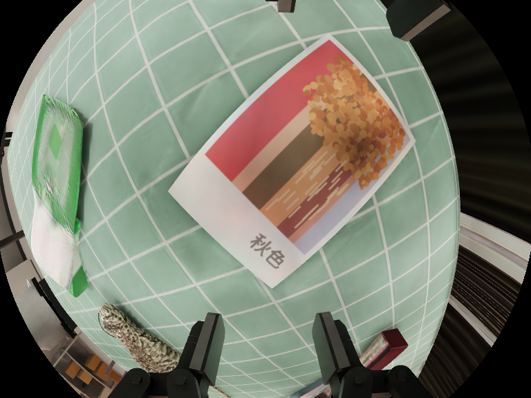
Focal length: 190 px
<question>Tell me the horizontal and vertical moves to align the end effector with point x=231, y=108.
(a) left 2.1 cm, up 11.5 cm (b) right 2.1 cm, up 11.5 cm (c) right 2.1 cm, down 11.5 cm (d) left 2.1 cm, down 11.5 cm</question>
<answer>a</answer>
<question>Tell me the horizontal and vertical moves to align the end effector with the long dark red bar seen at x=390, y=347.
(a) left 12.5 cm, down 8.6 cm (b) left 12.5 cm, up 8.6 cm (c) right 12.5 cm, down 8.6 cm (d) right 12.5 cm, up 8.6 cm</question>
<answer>c</answer>
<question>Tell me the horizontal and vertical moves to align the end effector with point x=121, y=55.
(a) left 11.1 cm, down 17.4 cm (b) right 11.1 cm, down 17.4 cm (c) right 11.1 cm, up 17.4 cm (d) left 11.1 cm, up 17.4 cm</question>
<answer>d</answer>
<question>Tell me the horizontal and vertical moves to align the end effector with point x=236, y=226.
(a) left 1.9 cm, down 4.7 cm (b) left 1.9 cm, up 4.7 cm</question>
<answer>b</answer>
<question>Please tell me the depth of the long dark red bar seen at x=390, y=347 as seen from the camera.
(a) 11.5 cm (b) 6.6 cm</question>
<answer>a</answer>
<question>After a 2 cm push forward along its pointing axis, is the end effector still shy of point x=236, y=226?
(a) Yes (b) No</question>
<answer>a</answer>
